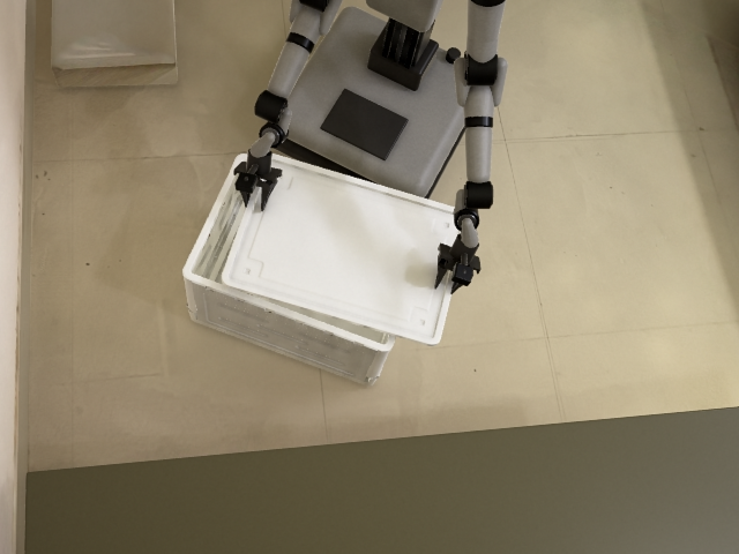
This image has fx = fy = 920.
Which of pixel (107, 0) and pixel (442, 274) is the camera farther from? Pixel (107, 0)
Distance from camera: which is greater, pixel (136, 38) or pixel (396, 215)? Pixel (136, 38)
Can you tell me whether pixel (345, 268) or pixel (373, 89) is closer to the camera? Pixel (345, 268)
